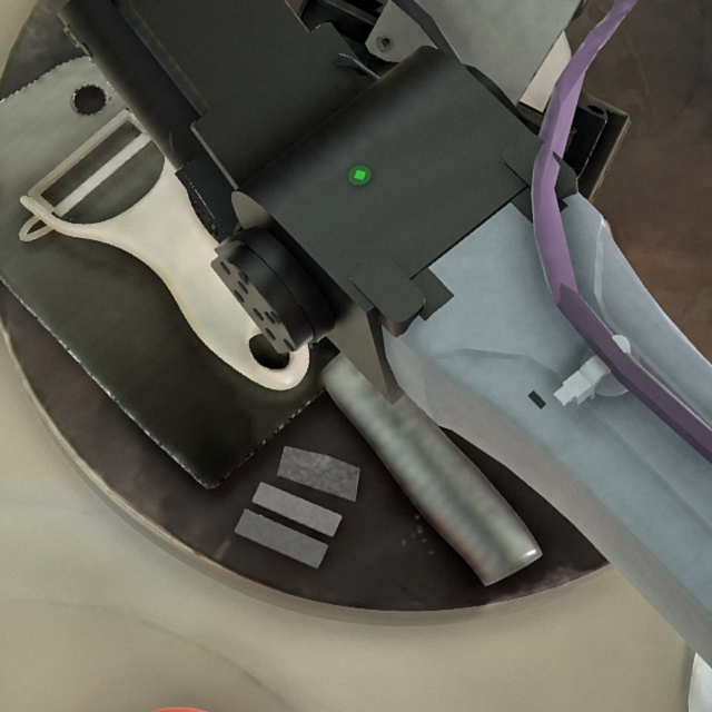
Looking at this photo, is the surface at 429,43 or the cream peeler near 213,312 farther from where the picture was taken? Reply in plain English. When the surface at 429,43 and the cream peeler near 213,312 are compared by camera distance, the farther is the cream peeler near 213,312.
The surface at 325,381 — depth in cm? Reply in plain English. The range from the camera to the surface at 325,381 is 99.7 cm.
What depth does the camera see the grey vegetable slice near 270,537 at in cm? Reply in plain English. The grey vegetable slice near 270,537 appears at a camera distance of 98.8 cm.
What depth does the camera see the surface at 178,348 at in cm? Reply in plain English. The depth of the surface at 178,348 is 100.2 cm.
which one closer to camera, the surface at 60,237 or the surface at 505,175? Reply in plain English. In the depth comparison of the surface at 60,237 and the surface at 505,175, the closer one is the surface at 505,175.
